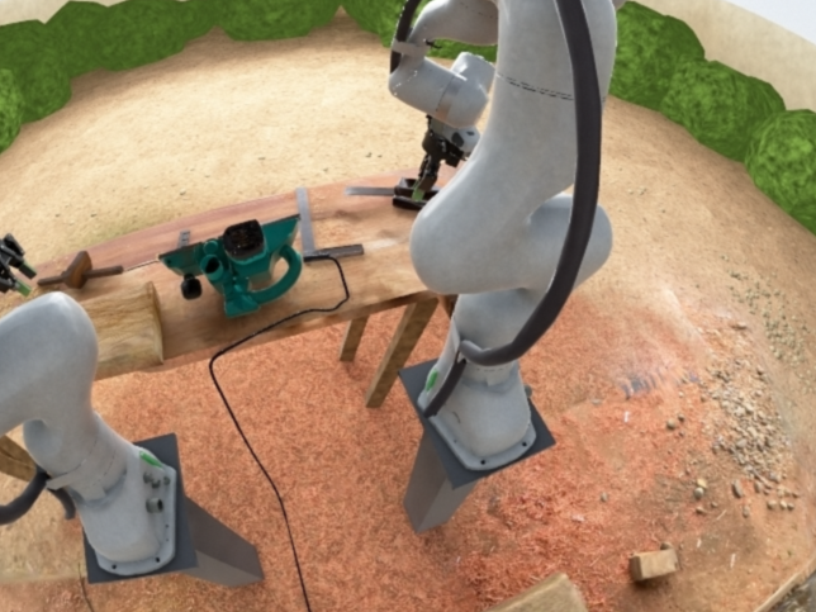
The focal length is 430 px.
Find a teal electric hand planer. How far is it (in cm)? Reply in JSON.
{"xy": [246, 247], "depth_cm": 75.4}
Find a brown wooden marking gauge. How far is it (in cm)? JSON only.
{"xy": [82, 267], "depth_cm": 87.9}
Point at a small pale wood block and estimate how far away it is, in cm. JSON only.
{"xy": [646, 570], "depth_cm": 102.4}
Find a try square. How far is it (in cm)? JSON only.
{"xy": [344, 250], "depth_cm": 95.3}
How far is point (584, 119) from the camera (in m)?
0.24
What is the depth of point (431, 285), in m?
0.45
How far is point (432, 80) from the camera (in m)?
0.65
